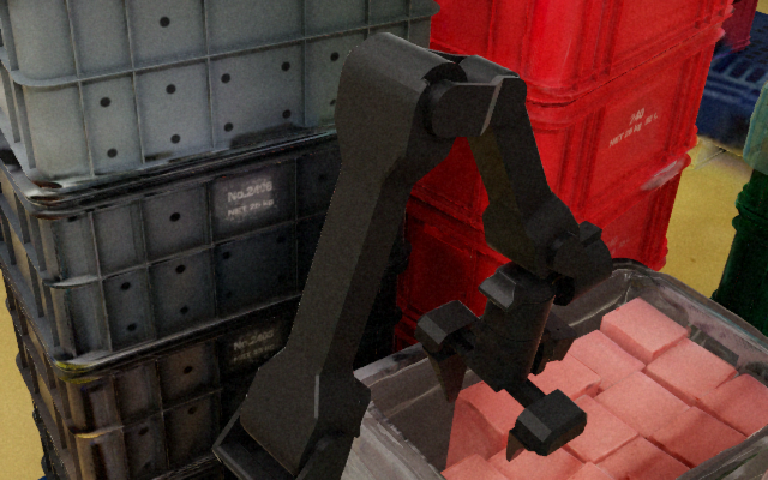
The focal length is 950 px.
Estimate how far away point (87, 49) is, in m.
0.931
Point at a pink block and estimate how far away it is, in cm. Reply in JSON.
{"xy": [625, 399], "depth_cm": 120.8}
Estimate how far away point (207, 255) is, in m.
1.149
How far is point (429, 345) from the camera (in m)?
0.945
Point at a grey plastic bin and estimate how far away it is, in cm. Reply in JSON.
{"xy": [753, 363], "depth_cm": 122.5}
